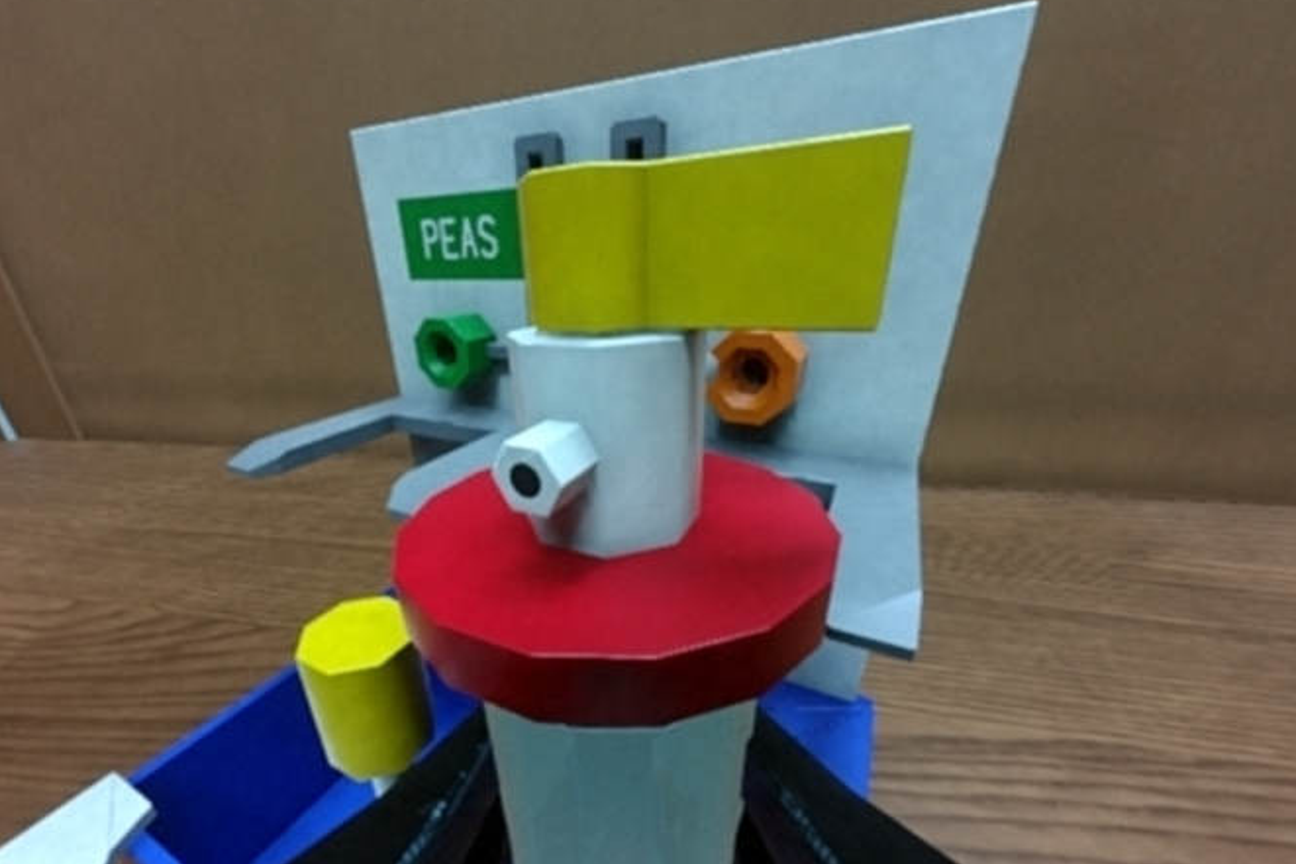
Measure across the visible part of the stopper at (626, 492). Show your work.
Real size ≈ 4.8 cm
Endpoints: (586, 724), (686, 156)
Apparent size = √((686 - 586)² + (724 - 156)²) = 577 px
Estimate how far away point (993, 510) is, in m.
0.384
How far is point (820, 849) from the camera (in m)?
0.049
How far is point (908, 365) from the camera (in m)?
0.109
